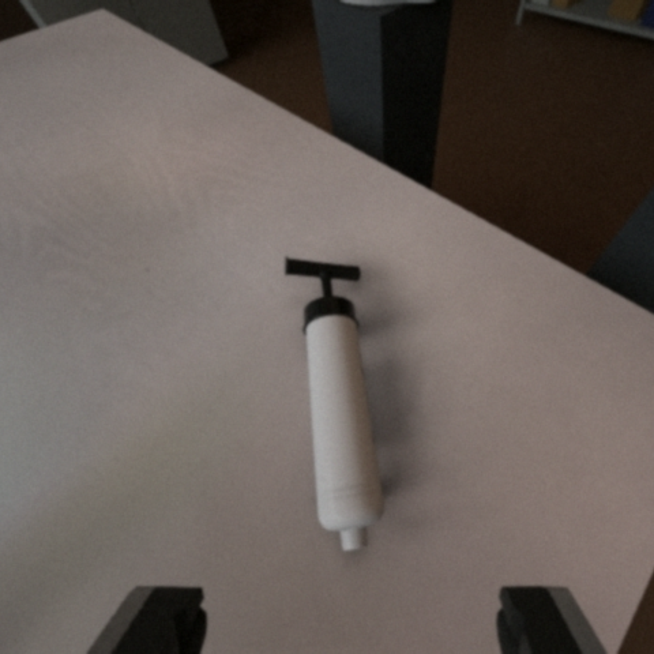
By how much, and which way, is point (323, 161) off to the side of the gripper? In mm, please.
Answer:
left: 47 mm
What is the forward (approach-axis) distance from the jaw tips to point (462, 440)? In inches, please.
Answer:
about 4.6 in
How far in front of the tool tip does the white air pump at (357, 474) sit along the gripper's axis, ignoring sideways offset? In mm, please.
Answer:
about 80 mm
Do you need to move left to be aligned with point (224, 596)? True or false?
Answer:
true
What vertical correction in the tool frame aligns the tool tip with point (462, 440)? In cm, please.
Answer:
down: 3.2 cm
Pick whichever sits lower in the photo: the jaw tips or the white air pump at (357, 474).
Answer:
the jaw tips
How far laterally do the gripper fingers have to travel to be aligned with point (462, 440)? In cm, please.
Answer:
right: 6.2 cm
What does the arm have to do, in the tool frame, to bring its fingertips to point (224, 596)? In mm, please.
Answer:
left: 72 mm, down: 93 mm, forward: 71 mm
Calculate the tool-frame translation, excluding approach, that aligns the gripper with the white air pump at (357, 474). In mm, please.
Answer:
left: 2 mm, down: 27 mm
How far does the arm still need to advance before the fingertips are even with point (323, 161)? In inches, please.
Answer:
about 13.1 in
